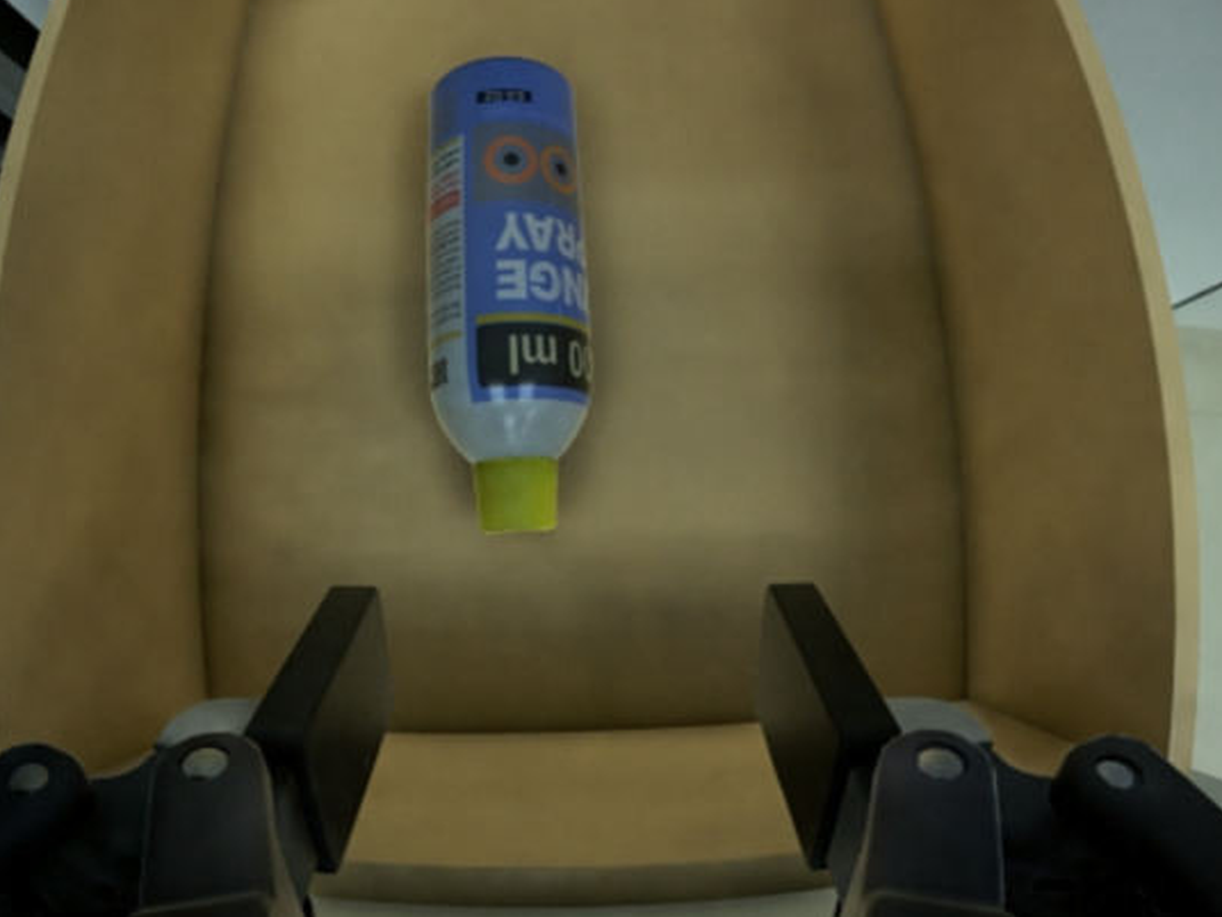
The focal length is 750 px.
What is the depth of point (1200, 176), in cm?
36.4
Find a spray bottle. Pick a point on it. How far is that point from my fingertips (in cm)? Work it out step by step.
Where the fingertips would meet: pixel (573, 634), depth ~ 11.2 cm
Spray bottle: pixel (482, 366), depth ~ 26.6 cm
Forward = object depth - fingertip depth = 26.6 - 11.2 = 15.4 cm
Right of the fingertips ~ -3.4 cm
Down from the fingertips ~ -7.1 cm
Total distance = sqrt(forward**2 + right**2 + down**2) = sqrt(15.4**2 + (-3.4)**2 + (-7.1)**2) = 17.3 cm
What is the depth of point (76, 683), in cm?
23.2
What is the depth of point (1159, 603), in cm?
17.9
